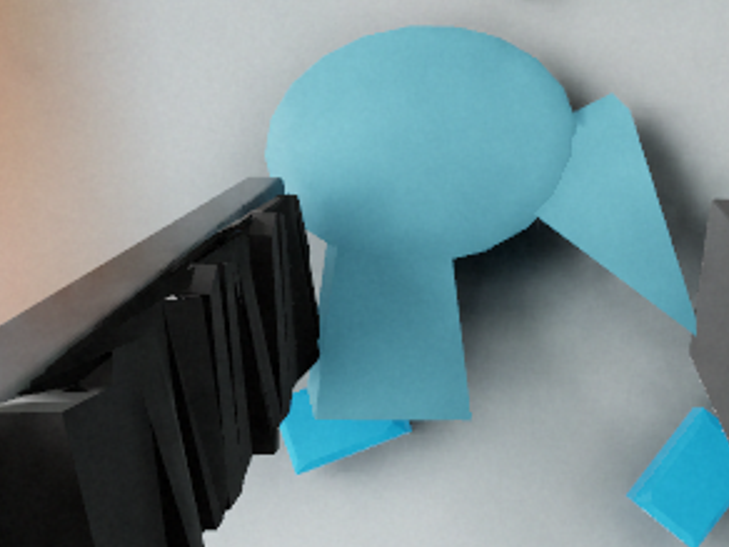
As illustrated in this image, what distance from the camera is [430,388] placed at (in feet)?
0.260

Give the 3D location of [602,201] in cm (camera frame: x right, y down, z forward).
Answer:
(2.8, -0.9, 8.2)

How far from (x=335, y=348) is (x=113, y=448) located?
0.040 m

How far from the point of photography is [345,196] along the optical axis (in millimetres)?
87

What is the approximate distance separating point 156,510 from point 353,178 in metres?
0.047

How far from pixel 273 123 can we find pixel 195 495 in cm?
5.0

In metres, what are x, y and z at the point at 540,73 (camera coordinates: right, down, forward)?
(0.022, -0.024, 0.089)

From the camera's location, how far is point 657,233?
0.080m

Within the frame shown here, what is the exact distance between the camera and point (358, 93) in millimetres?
91

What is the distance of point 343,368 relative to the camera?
3.23 inches

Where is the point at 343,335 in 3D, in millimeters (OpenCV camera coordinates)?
(-2, 7, 83)

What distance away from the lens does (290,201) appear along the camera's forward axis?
0.250 feet

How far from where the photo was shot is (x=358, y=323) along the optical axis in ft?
0.273

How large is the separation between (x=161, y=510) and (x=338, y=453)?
3.6 centimetres

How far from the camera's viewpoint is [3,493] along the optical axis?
3.9cm

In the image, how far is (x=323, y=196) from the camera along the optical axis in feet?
0.288
